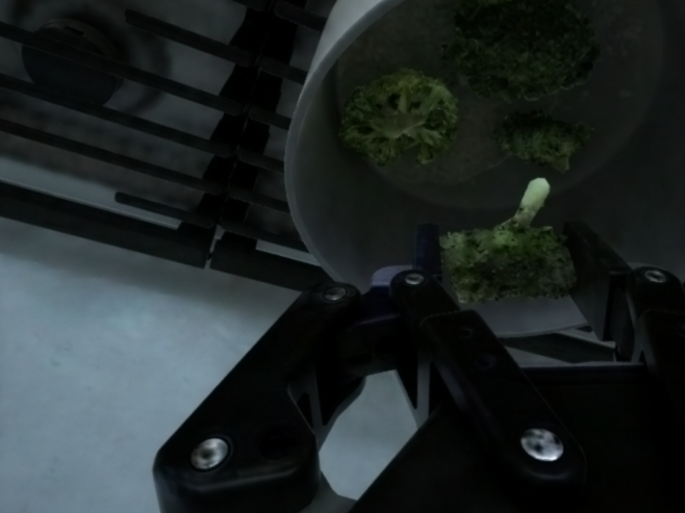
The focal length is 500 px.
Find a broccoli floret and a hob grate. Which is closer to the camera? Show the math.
Broccoli floret: pixel (525, 144), depth ~ 28.0 cm
Hob grate: pixel (302, 276), depth ~ 41.2 cm
Compare the depths: 28.0 < 41.2
Answer: broccoli floret
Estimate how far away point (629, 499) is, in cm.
6.8
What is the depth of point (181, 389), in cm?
38.6
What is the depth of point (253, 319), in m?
0.451
